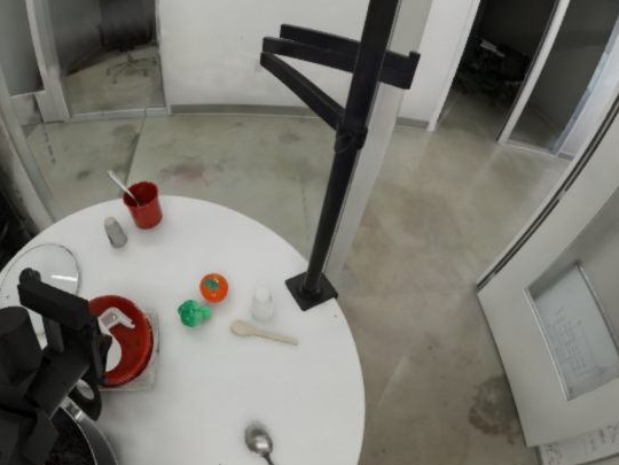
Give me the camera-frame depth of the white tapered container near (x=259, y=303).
53.0cm
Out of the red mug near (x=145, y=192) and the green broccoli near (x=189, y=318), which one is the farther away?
the red mug
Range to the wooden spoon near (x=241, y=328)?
55.5cm
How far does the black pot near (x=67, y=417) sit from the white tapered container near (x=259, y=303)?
43.9cm
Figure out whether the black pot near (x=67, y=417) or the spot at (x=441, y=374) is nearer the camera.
the black pot near (x=67, y=417)
